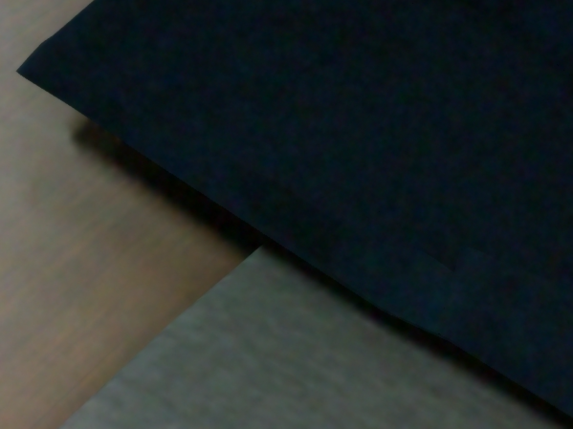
For this image, determine the depth of the spot at pixel (410, 34). Report lengths in centimetres.
Roughly 40.4 cm from the viewpoint.
How far off is the spot at pixel (249, 375) from the spot at pixel (448, 34) in centimetres?
approx 8.4 cm
What distance is the spot at pixel (371, 200) from the camera at in centimetres?
Its depth is about 37.7 cm.
camera distance: the spot at pixel (249, 375) less than the spot at pixel (503, 100)?
yep
Give me the depth of the spot at pixel (165, 231). Report lengths in centimetres.
The camera is 37.9 cm from the spot at pixel (165, 231).
